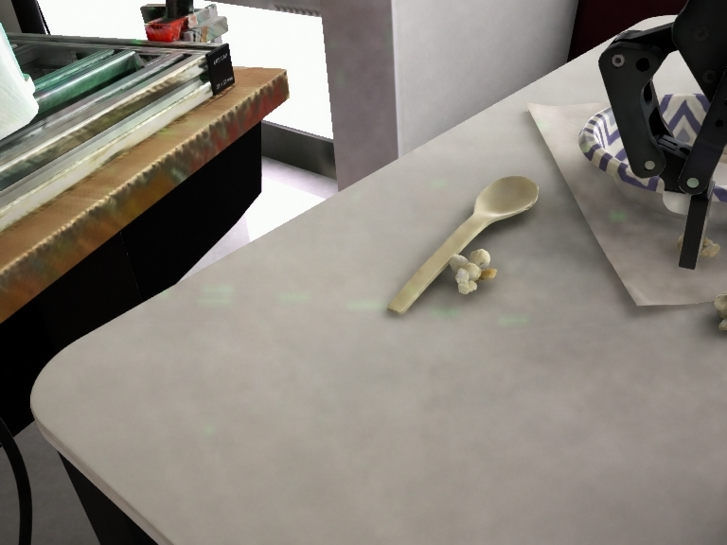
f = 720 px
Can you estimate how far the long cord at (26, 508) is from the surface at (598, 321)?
Around 32.8 cm.
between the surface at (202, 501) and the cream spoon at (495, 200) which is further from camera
The cream spoon at (495, 200).
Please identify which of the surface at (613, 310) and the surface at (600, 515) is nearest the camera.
The surface at (600, 515).
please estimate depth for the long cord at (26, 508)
Around 40.5 cm.
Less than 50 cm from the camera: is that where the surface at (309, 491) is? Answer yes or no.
Yes.
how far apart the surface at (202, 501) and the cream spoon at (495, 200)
Around 26.6 cm.
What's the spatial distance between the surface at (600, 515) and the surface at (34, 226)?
Around 38.4 cm.
